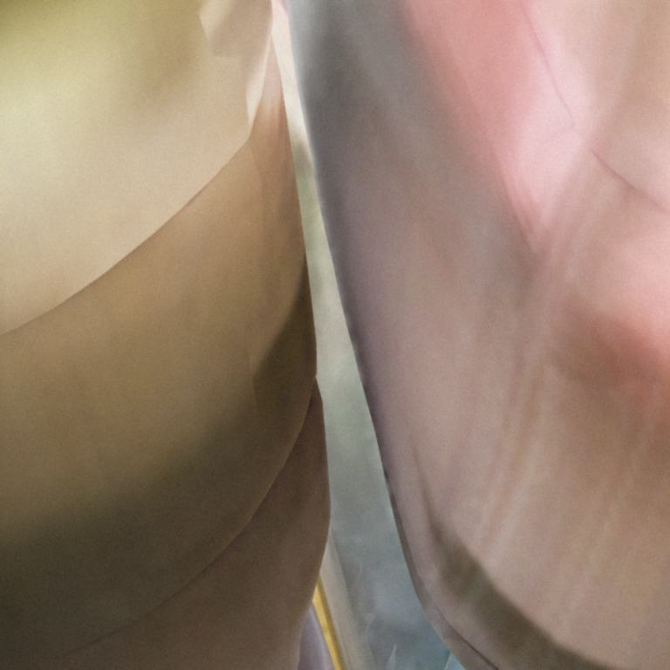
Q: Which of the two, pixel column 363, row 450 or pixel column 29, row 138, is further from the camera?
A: pixel column 363, row 450
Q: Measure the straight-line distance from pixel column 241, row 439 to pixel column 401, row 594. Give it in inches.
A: 5.2 in
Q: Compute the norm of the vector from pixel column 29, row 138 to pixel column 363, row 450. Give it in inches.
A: 8.5 in
